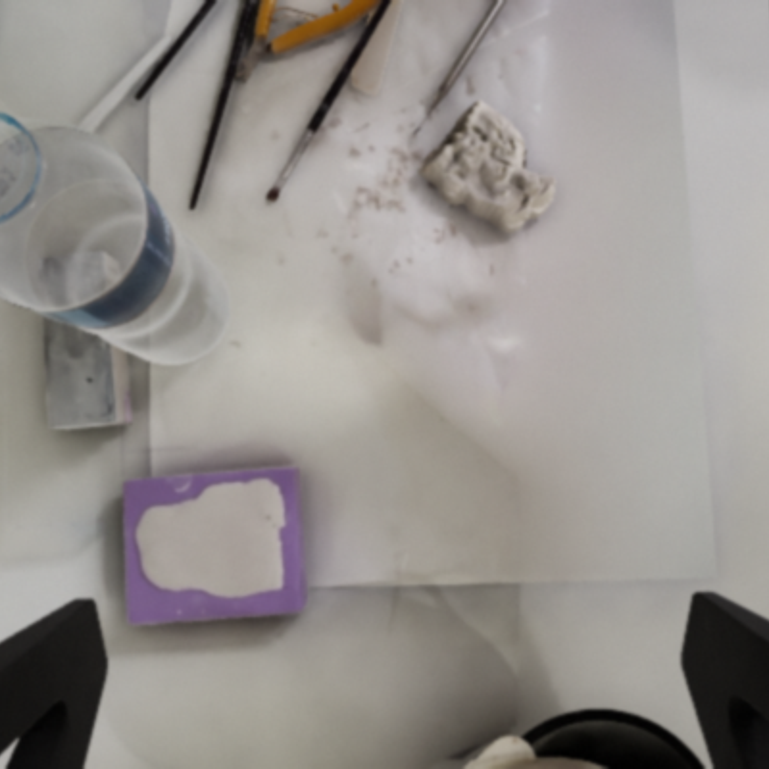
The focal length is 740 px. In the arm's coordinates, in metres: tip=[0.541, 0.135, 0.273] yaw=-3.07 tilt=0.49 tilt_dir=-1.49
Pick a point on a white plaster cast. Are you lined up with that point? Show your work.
White plaster cast: pixel (185, 556)
Spot straight below the gripper: (383, 494)
Error right in the image ≈ -0.102 m
Error up in the image ≈ -0.029 m
Image right, in the arm's axes = (cos(yaw), sin(yaw)) = (cos(-3.07), sin(-3.07)) = (-0.997, -0.072)
Image up, in the arm's axes = (-sin(yaw), cos(yaw)) = (0.072, -0.997)
Move = error right × image right + error up × image up = -0.102 × (-0.997, -0.072) + (-0.029) × (0.072, -0.997) = (0.100, 0.036) m
Target = tip + move = (0.541, 0.135) + (0.100, 0.036) = (0.641, 0.171) m
Length of the move = √(0.100² + 0.036²) = 0.106 m
Lined up (within 0.02 m)? 0.106 ≥ 0.02, so no
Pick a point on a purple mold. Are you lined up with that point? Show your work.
Purple mold: pixel (145, 602)
Spot straight below the gripper: (383, 494)
Error right in the image ≈ -0.123 m
Error up in the image ≈ -0.051 m
Image right, in the arm's axes = (cos(yaw), sin(yaw)) = (cos(-3.07), sin(-3.07)) = (-0.997, -0.072)
Image up, in the arm's axes = (-sin(yaw), cos(yaw)) = (0.072, -0.997)
Move = error right × image right + error up × image up = -0.123 × (-0.997, -0.072) + (-0.051) × (0.072, -0.997) = (0.119, 0.060) m
Target = tip + move = (0.541, 0.135) + (0.119, 0.060) = (0.660, 0.195) m
Length of the move = √(0.119² + 0.060²) = 0.133 m
Lined up (within 0.02 m)? 0.133 ≥ 0.02, so no
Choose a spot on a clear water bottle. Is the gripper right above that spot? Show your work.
Clear water bottle: pixel (93, 231)
Spot straight below the gripper: (383, 494)
Error right in the image ≈ -0.087 m
Error up in the image ≈ 0.093 m
Image right, in the arm's axes = (cos(yaw), sin(yaw)) = (cos(-3.07), sin(-3.07)) = (-0.997, -0.072)
Image up, in the arm's axes = (-sin(yaw), cos(yaw)) = (0.072, -0.997)
Move = error right × image right + error up × image up = -0.087 × (-0.997, -0.072) + 0.093 × (0.072, -0.997) = (0.093, -0.086) m
Target = tip + move = (0.541, 0.135) + (0.093, -0.086) = (0.634, 0.049) m
Length of the move = √(0.093² + (-0.086)²) = 0.127 m
Lined up (within 0.02 m)? 0.127 ≥ 0.02, so no
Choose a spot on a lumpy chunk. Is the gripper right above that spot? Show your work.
Lumpy chunk: pixel (479, 173)
Spot straight below the gripper: (383, 494)
Error right in the image ≈ 0.054 m
Error up in the image ≈ 0.171 m
Image right, in the arm's axes = (cos(yaw), sin(yaw)) = (cos(-3.07), sin(-3.07)) = (-0.997, -0.072)
Image up, in the arm's axes = (-sin(yaw), cos(yaw)) = (0.072, -0.997)
Move = error right × image right + error up × image up = 0.054 × (-0.997, -0.072) + 0.171 × (0.072, -0.997) = (-0.042, -0.174) m
Target = tip + move = (0.541, 0.135) + (-0.042, -0.174) = (0.499, -0.039) m
Length of the move = √((-0.042)² + (-0.174)²) = 0.179 m
Lined up (within 0.02 m)? 0.179 ≥ 0.02, so no
